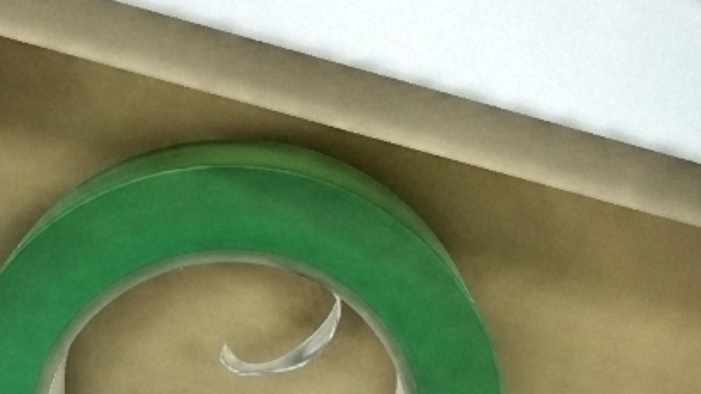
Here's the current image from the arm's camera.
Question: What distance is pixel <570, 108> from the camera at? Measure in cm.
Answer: Around 13.5 cm.

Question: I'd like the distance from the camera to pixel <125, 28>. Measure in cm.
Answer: Around 15.2 cm.

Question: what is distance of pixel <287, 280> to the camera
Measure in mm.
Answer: Around 247 mm.

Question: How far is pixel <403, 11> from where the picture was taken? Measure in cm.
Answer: Around 13.1 cm.

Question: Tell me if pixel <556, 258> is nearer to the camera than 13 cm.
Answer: No.

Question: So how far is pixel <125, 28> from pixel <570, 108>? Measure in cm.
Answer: Around 6.2 cm.

